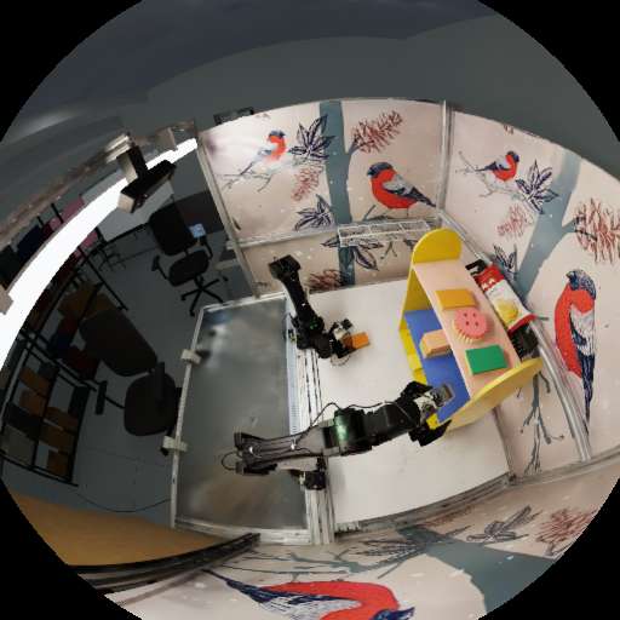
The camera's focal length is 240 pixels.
Query: Give an estimate of the distance between the green cleaning sponge located at (484, 363) and the black basket located at (528, 342).
Result: Roughly 0.25 m
Query: What margin of depth does the surface at (300, 159) have over the green cleaning sponge located at (484, 363)?
Result: Roughly 0.36 m
Query: Camera-to-black basket located at (528, 342) range?
Result: Roughly 0.53 m
Query: need distance the surface at (297, 223) to the surface at (382, 328)
Result: Roughly 0.64 m
Query: How far away from the viewer does the surface at (401, 174) sit?
Result: Roughly 0.91 m
